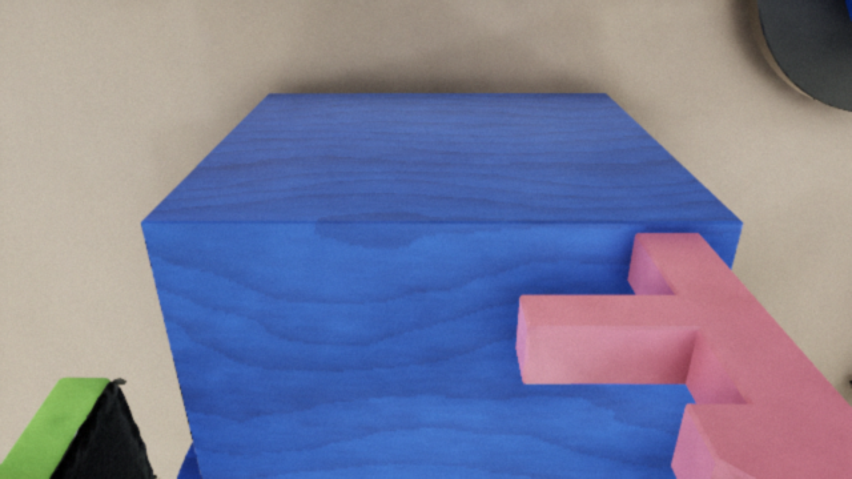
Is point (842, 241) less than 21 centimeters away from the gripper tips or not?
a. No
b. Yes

b

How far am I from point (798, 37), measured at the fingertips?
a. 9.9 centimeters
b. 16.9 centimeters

a

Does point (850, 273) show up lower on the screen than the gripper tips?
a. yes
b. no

b

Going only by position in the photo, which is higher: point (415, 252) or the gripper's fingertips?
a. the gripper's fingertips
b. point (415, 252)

b

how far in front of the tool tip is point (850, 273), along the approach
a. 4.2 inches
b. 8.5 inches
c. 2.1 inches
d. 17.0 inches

c

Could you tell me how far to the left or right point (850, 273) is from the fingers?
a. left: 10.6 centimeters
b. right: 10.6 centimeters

b

